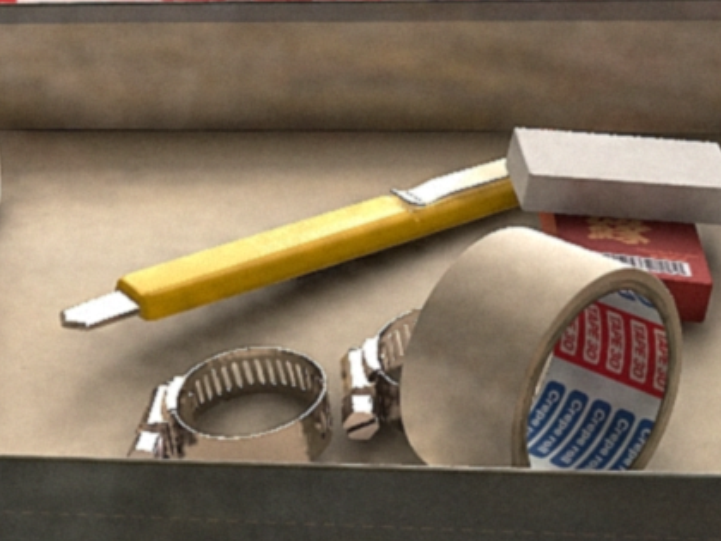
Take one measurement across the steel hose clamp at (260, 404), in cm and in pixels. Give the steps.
True span ≈ 4.1 cm
Opposite edges: (145, 404), (329, 404)
Span in pixels = 329 - 145 = 184 px
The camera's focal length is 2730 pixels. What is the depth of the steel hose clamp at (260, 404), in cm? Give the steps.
Distance = focal length * true span / span in pixels = 2730 * 4.1 / 184 = 60.8 cm
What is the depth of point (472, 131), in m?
0.72
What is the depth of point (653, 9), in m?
0.70
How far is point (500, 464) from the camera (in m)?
0.53
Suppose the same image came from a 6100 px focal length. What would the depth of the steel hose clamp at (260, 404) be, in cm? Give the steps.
Distance = focal length * true span / span in pixels = 6100 * 4.1 / 184 = 135.9 cm
